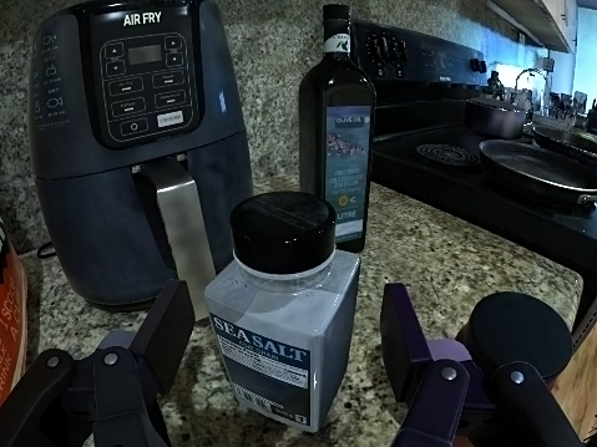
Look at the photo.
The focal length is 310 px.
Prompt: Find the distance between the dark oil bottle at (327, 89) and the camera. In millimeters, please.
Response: 293 millimeters

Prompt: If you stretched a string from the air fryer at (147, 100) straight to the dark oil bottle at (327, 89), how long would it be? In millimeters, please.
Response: 173 millimeters

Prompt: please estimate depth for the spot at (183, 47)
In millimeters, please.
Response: 225 millimeters

